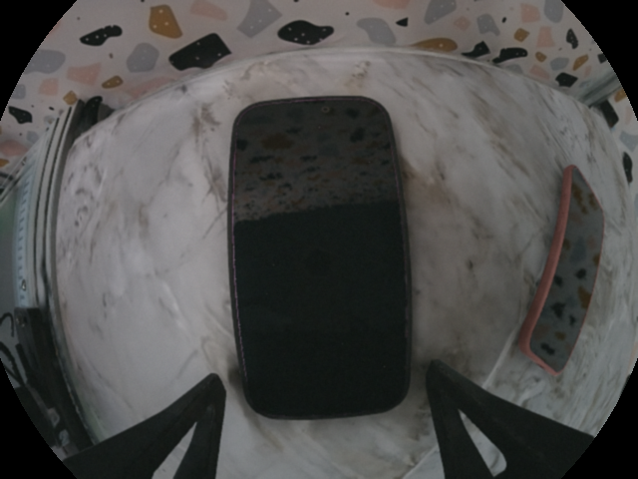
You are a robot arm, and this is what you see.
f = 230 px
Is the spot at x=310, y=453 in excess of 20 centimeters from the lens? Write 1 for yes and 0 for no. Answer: 0
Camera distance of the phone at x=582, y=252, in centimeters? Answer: About 9.1 centimeters.
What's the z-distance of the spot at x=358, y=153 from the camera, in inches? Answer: About 3.7 inches.
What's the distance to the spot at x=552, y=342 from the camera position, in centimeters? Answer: About 8.6 centimeters.
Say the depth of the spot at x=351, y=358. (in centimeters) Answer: About 8.7 centimeters.
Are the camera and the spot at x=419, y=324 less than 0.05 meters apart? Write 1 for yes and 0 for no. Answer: 0
